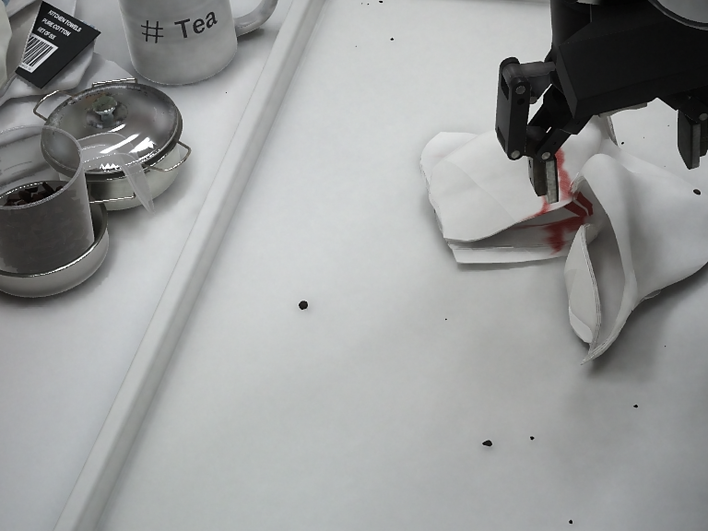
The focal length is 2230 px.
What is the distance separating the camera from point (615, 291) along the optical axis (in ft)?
4.723

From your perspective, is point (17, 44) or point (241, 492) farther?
point (17, 44)

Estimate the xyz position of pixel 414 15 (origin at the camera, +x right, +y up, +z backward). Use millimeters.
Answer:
(46, 190, -1697)

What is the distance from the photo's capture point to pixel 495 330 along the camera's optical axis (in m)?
1.448

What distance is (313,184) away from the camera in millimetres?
1570

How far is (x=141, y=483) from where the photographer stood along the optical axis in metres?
1.388

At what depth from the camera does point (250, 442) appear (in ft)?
4.601

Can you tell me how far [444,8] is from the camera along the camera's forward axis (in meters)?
1.698

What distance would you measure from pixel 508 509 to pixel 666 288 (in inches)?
8.25

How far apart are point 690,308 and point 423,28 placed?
358mm

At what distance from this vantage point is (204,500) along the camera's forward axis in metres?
1.372

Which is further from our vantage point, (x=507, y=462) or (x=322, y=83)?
(x=322, y=83)

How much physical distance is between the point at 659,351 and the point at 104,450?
0.355 meters

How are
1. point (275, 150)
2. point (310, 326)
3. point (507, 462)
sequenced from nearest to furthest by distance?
point (507, 462) < point (310, 326) < point (275, 150)

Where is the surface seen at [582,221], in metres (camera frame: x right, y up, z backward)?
(0.154, 0.030, -1.507)

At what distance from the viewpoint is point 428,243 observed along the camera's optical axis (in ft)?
4.967

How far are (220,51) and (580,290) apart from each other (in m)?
0.382
